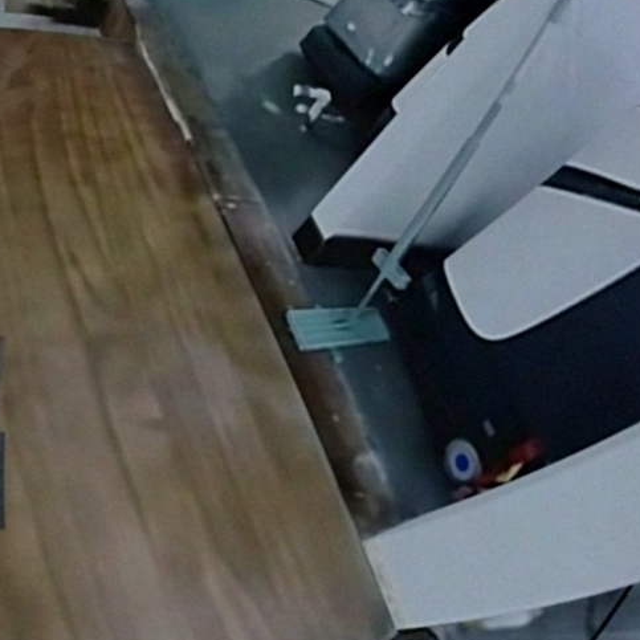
The scene depth at the teal flat mop seen at (346, 329) is 1.36 m.
A string stretched from pixel (505, 224) to the teal flat mop seen at (346, 329) would measure 0.51 m.
The additional distance from the camera to pixel (373, 317), beyond pixel (533, 365), is 0.33 m.
The real-world distance between pixel (373, 317) and pixel (506, 379) is approximately 0.45 m.
